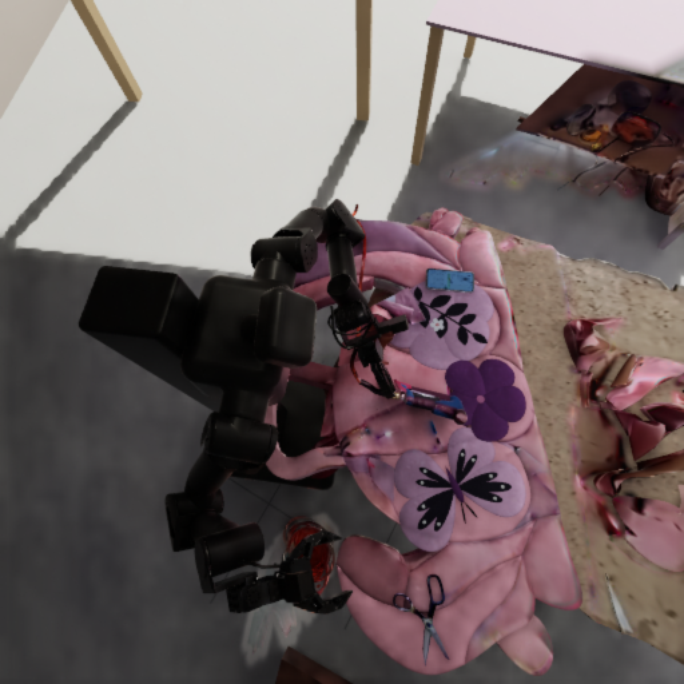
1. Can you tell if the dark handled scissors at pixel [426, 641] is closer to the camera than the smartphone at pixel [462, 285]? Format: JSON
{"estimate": true}
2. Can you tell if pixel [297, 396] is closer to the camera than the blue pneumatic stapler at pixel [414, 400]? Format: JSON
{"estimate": false}
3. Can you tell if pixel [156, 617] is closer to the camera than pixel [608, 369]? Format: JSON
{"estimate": false}
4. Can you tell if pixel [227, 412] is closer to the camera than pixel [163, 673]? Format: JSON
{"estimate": true}
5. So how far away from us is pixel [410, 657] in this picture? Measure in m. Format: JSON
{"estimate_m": 1.09}
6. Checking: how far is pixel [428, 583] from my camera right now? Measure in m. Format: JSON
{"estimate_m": 1.14}
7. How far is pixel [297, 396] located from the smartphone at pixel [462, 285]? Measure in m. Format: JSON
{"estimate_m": 1.10}
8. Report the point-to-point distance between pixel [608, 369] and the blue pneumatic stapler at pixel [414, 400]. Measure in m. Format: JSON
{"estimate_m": 0.73}
